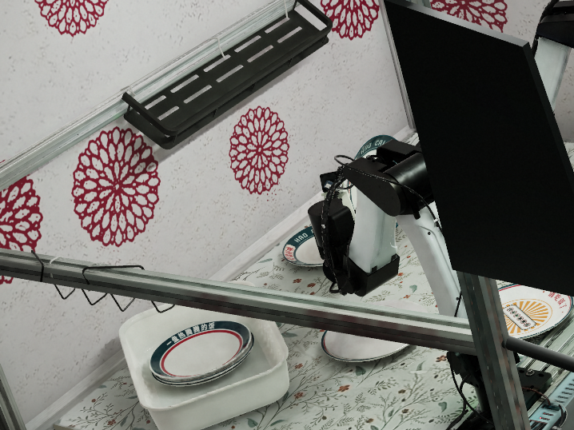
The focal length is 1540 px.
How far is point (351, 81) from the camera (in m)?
3.20
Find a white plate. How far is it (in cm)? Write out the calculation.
Pixel: (214, 340)
Opposite edges: (149, 367), (251, 333)
Apparent size = √((251 − 149)² + (367 − 333)²) = 108 px
Physical size ≈ 17.9 cm
Depth = focal length × physical size / apparent size = 1540 × 17.9 / 108 = 255.2 cm
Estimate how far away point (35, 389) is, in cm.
258.8
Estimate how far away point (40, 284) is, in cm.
258.1
